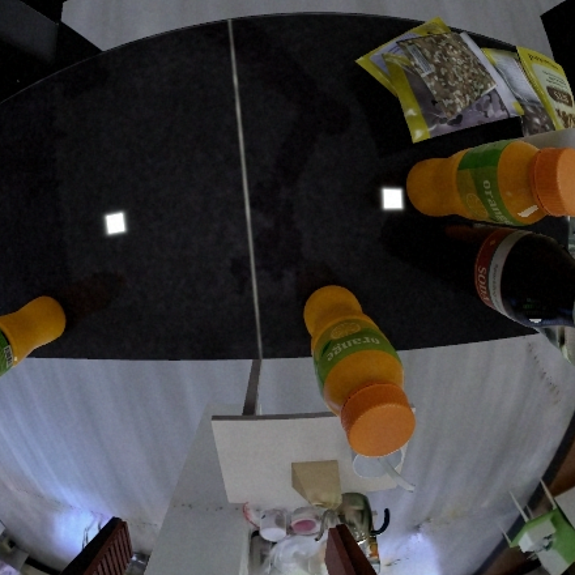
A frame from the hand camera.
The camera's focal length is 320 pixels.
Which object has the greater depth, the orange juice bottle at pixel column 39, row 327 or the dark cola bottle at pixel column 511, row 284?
the orange juice bottle
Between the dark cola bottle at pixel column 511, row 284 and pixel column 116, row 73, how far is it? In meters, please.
~0.347 m
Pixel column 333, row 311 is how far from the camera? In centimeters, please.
~20.5 cm
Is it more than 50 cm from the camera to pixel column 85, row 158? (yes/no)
no
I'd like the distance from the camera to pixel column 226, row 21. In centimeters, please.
~21.1 cm
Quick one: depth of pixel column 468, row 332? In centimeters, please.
~28.6 cm
